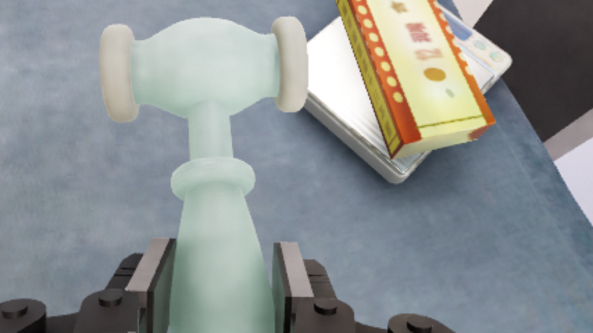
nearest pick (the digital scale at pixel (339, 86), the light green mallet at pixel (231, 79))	The light green mallet.
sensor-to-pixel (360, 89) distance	0.32m.
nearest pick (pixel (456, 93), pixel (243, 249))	Pixel (243, 249).
